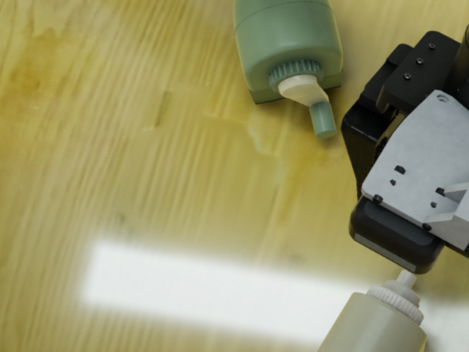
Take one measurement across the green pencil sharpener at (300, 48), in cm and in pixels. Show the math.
Real size ≈ 6.2 cm
Edge pixels: (240, 61), (339, 40)
Apparent size = sqrt((339 - 240)^2 + (61 - 40)^2) = 101 px
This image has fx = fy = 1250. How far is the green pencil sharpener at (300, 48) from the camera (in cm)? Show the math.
Depth = focal length * real size / apparent size = 1250 * 6.2 / 101 = 76.7 cm
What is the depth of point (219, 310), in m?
0.757
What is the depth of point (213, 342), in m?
0.749
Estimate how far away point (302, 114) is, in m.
0.806
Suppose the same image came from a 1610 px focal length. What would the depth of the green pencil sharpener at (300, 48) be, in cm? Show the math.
Depth = focal length * real size / apparent size = 1610 * 6.2 / 101 = 98.8 cm
